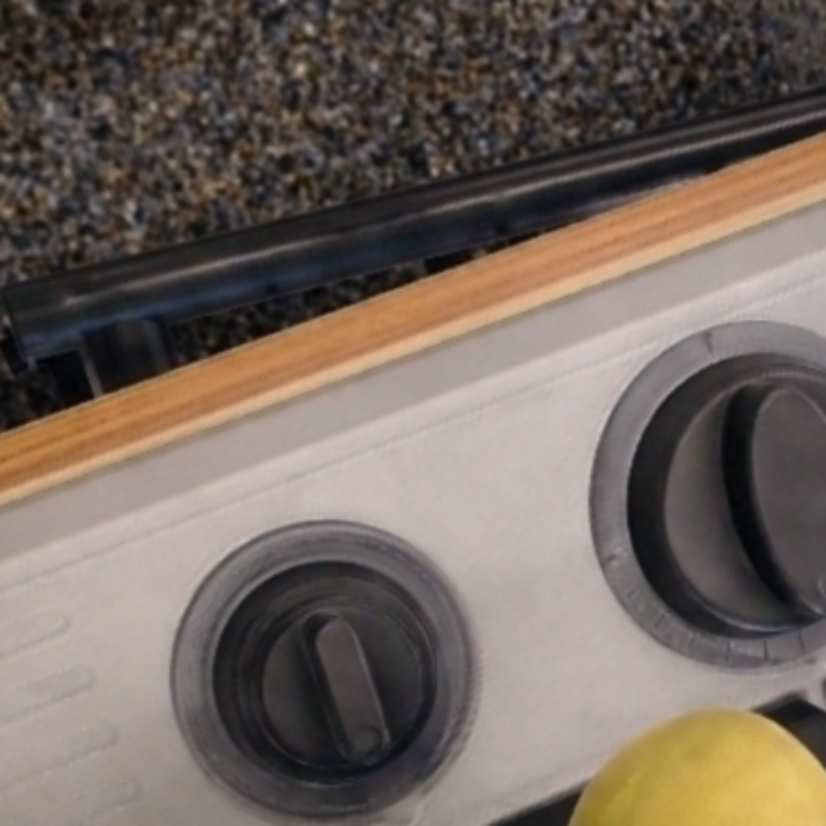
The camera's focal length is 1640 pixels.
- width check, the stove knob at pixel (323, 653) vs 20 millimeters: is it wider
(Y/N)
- Y
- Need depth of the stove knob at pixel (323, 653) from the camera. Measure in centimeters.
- Roughly 24.0 centimeters from the viewpoint.
